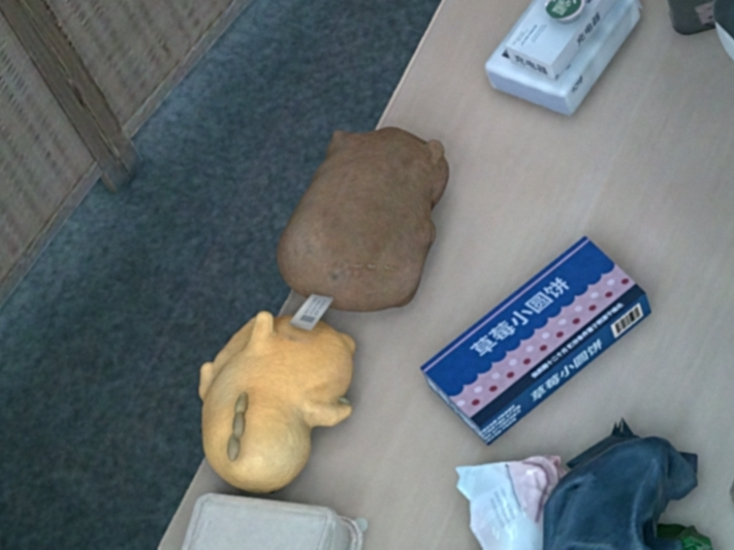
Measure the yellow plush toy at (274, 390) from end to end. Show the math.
Physical size ≈ 18.8 cm
Endpoints: (210, 465), (331, 327)
Size in the image = √((331 - 210)² + (465 - 327)²) = 184 px
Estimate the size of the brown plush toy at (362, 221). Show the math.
Physical size ≈ 20.4 cm
Endpoints: (334, 308), (393, 126)
Size in the image = √((393 - 334)² + (308 - 126)²) = 191 px
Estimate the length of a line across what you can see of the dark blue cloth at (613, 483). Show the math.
Physical size ≈ 13.2 cm
Endpoints: (557, 483), (697, 483)
Size in the image = 697 - 557 = 140 px
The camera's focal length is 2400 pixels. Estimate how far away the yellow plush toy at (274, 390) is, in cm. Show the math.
Depth = focal length × physical size / size in the image = 2400 × 18.8 / 184 = 245.2 cm
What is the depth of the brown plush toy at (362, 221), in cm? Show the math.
Depth = focal length × physical size / size in the image = 2400 × 20.4 / 191 = 256.3 cm
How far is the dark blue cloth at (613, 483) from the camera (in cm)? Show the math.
Depth = focal length × physical size / size in the image = 2400 × 13.2 / 140 = 226.3 cm
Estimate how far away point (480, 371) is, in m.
2.352
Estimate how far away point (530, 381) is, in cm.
233.2
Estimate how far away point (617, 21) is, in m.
2.545
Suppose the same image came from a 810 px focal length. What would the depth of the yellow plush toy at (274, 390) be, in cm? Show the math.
Depth = focal length × physical size / size in the image = 810 × 18.8 / 184 = 82.8 cm
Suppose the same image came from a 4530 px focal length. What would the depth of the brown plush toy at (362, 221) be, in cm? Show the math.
Depth = focal length × physical size / size in the image = 4530 × 20.4 / 191 = 483.8 cm
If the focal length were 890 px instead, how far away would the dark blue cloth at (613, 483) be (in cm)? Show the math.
Depth = focal length × physical size / size in the image = 890 × 13.2 / 140 = 83.9 cm
